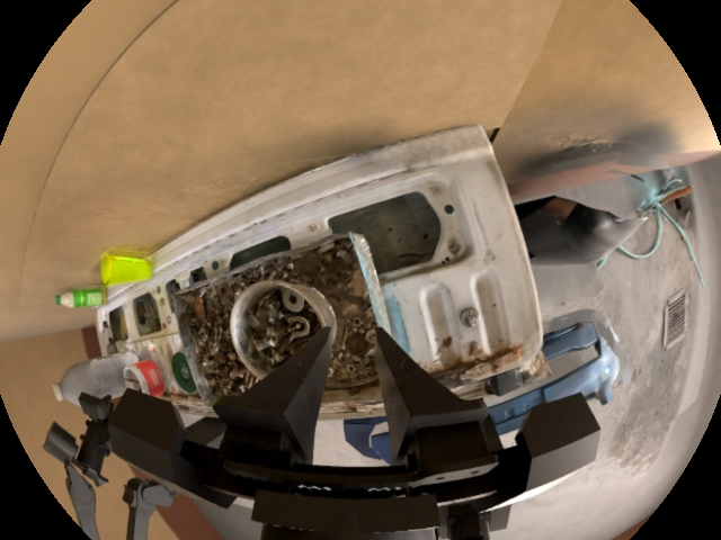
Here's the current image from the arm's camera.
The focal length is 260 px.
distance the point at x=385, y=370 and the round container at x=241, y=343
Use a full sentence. The estimated distance from the round container at x=241, y=343 to the point at x=385, y=370 is 282 millimetres.
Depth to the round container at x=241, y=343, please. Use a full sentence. In this image, the depth of the round container at x=241, y=343 is roughly 323 millimetres.
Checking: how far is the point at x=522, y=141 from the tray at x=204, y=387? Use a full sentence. distance from the point at x=522, y=141 to the tray at x=204, y=387 is roughly 848 millimetres
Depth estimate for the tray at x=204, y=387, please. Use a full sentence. In this image, the depth of the tray at x=204, y=387 is roughly 436 millimetres.
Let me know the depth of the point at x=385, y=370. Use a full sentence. The camera is separated from the point at x=385, y=370 by 108 millimetres.
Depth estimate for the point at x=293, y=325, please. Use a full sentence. In camera coordinates, the point at x=293, y=325 has a depth of 350 millimetres.
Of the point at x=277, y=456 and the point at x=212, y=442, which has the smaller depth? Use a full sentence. Looking at the point at x=277, y=456 and the point at x=212, y=442, the camera sits closer to the point at x=277, y=456.
